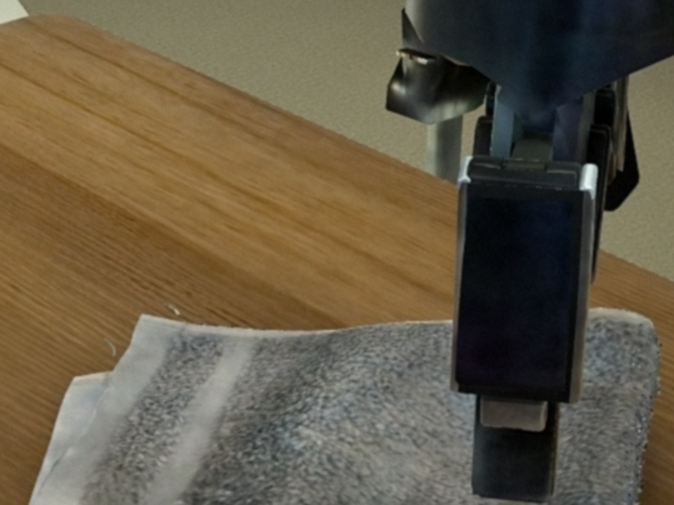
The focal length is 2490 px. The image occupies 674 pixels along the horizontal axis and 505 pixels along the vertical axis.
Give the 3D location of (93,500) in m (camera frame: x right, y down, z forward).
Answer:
(-0.068, 0.069, 0.687)

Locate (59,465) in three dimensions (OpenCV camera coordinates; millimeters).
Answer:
(-79, 61, 704)

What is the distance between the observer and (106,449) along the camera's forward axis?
2.344 feet

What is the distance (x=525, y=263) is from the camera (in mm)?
599

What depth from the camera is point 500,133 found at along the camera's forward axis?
62.2 cm

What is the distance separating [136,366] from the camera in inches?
30.24

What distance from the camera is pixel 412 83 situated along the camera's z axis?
3.331ft

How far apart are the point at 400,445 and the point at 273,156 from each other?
252 millimetres

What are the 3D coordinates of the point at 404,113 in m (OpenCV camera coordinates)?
(0.028, -0.057, 1.020)

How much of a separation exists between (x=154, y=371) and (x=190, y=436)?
43 mm

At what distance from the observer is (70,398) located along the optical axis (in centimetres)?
77.7

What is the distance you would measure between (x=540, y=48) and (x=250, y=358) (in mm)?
201

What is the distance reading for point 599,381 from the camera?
0.745 meters

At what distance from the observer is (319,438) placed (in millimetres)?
718

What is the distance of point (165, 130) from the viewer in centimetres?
97.8

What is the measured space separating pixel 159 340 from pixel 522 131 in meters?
0.198

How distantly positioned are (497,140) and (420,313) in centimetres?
22.4
